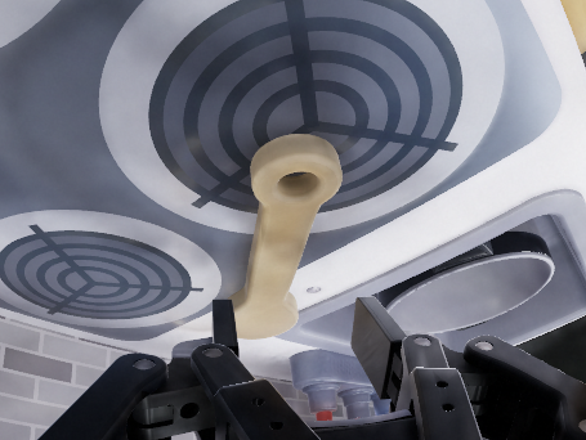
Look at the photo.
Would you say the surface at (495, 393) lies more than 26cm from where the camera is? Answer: no
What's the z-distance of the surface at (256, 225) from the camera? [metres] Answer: 0.162m
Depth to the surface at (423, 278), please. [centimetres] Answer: 26.0cm
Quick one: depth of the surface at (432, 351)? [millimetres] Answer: 123mm
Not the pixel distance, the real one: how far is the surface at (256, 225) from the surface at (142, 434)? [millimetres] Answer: 81mm
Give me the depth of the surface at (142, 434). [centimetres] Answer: 10.6cm
